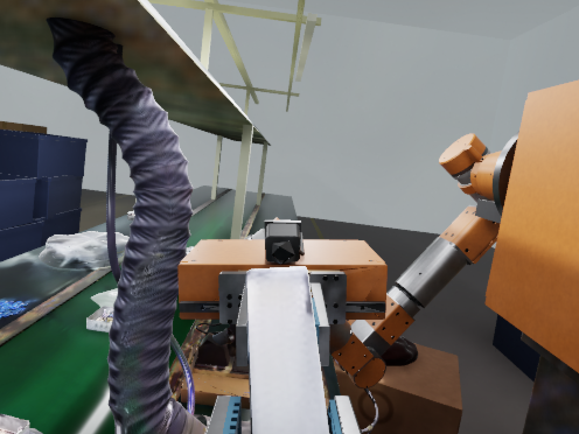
Input: quick q: pixel [314, 363] under 66 mm from the cam?
1. Yes
2. No
Output: 2
Input: What's the camera depth reading for pixel [111, 190]?
1. 324 mm
2. 486 mm
Output: 2
Input: How far from the camera would you say the ribbed fume hose at [151, 329] is?
1. 443 mm
2. 210 mm
3. 935 mm
Output: 1
